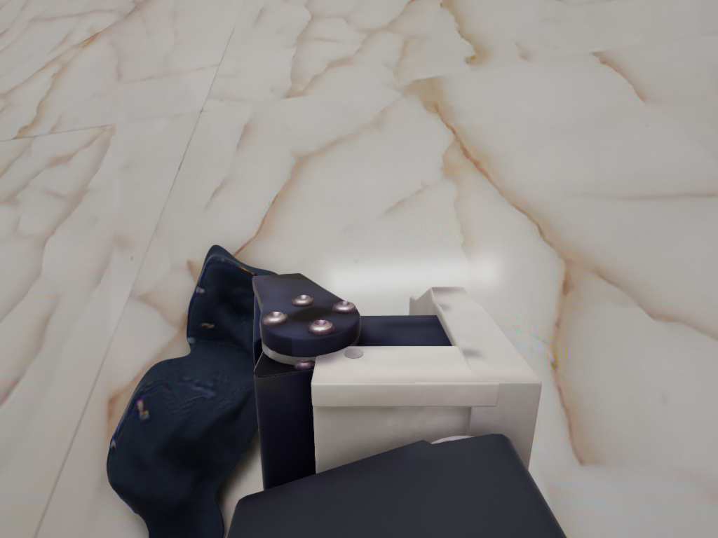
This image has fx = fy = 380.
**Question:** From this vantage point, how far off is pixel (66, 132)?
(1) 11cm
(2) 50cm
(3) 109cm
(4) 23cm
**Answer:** 2

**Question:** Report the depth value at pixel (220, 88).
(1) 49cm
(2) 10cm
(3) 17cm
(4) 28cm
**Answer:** 1

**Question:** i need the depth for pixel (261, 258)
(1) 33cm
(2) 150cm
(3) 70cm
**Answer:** 1

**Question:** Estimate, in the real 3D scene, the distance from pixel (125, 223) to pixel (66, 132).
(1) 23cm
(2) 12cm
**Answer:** 1

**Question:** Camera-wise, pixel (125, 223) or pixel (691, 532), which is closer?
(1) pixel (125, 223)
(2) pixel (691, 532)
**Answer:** 2

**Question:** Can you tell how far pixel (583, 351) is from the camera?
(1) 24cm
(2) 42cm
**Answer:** 1

